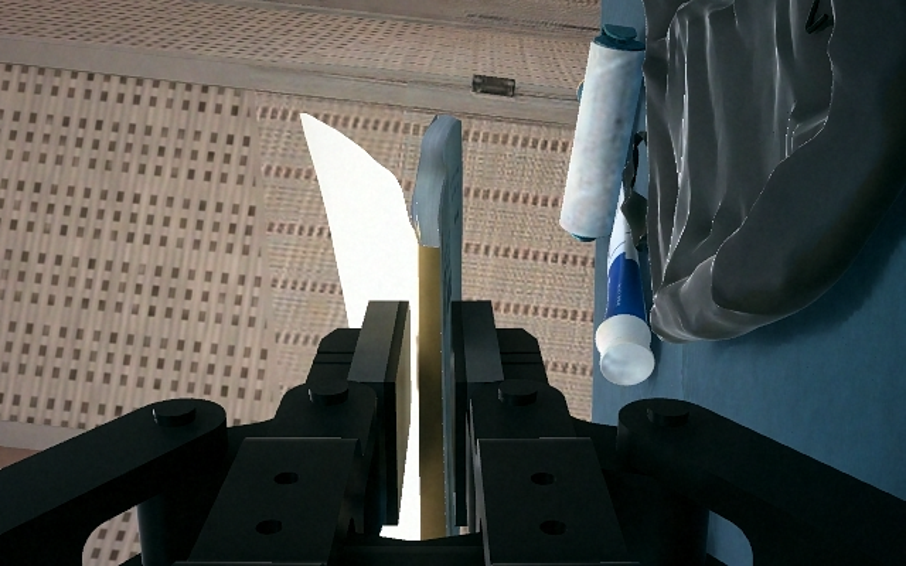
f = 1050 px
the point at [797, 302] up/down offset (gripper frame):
down by 0.057 metres
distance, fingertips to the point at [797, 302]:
0.243 metres
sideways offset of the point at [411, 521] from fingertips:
left by 0.006 metres
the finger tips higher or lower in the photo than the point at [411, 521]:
higher
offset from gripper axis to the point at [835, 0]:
right by 0.123 metres / up by 0.049 metres
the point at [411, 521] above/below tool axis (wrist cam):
down by 0.067 metres
